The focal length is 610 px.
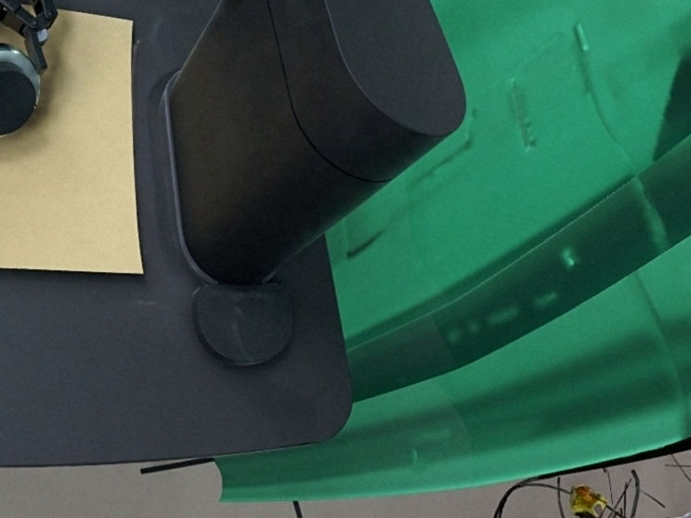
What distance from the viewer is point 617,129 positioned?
0.451 meters

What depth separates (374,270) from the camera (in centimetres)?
71.0

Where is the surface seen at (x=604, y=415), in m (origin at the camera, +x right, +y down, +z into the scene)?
(0.219, 0.132, 0.471)

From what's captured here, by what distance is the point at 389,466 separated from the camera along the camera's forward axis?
0.702 meters

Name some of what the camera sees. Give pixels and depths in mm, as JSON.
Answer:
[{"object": "black coffee machine", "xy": [322, 135], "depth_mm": 372}]

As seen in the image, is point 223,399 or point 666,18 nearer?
point 666,18

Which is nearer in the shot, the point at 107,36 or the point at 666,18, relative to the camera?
the point at 666,18

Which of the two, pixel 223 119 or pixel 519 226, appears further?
pixel 519 226

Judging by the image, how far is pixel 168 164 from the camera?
1.890ft

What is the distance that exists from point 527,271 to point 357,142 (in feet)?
0.801

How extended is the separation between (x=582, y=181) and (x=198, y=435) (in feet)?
1.299

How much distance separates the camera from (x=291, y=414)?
563 millimetres

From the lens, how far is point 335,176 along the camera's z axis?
0.394 m

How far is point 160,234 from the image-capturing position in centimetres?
55.4

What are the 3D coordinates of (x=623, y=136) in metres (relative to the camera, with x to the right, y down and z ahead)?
(0.226, -0.094, 0.450)

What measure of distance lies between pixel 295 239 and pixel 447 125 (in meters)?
0.163

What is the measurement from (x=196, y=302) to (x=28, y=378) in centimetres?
16.4

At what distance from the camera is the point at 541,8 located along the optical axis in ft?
1.761
